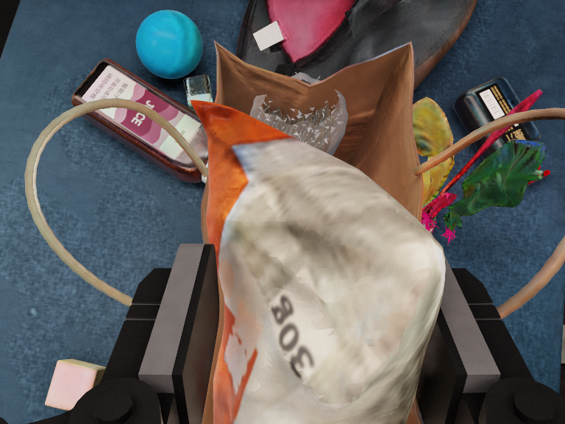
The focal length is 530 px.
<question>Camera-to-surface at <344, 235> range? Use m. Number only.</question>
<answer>0.083</answer>
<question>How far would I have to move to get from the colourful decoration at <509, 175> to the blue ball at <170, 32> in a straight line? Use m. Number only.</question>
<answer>0.315</answer>
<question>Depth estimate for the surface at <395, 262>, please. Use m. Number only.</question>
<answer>0.072</answer>
